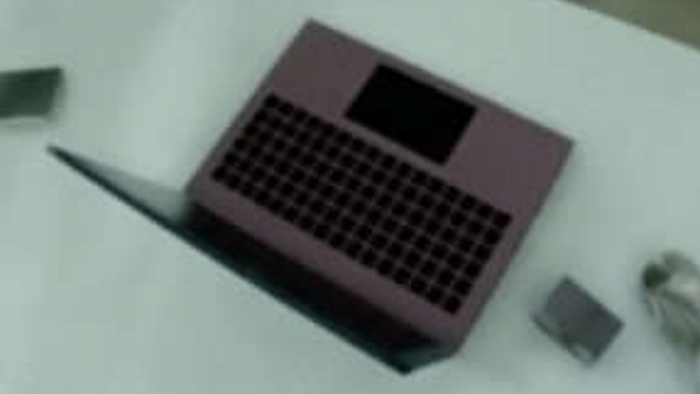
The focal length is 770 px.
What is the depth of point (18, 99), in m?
0.873
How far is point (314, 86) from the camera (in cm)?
79.6
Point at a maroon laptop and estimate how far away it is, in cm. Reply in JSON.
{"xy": [387, 253], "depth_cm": 70.6}
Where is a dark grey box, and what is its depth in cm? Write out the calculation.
Location: (566, 324)
Edge pixels: (558, 345), (597, 298)
Size in the image = √((597 - 558)² + (345 - 298)²) = 61 px
Actual size ≈ 5.3 cm
Depth = focal length · actual size / size in the image = 770 · 5.3 / 61 = 66.9 cm
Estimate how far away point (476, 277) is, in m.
0.682
